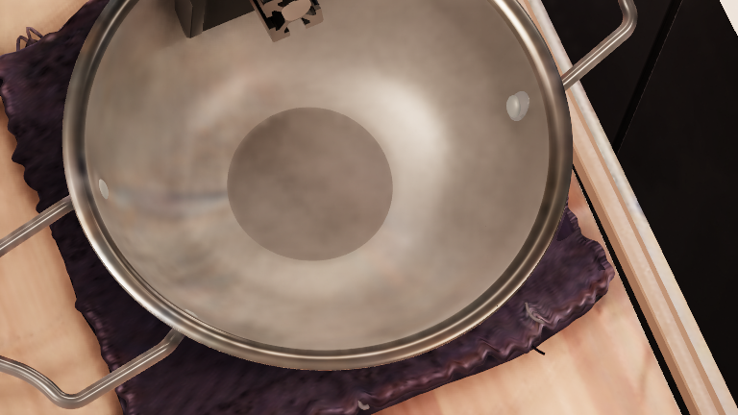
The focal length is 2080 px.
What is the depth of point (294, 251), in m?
0.420
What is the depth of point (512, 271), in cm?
38.7
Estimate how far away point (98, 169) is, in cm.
40.1
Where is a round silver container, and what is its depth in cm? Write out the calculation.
Location: (210, 144)
Edge pixels: (53, 204), (565, 204)
Size in pixels = 565 - 53 = 512 px
Physical size ≈ 9.7 cm
Distance = focal length * physical size / size in pixels = 2080 * 9.7 / 512 = 39.4 cm
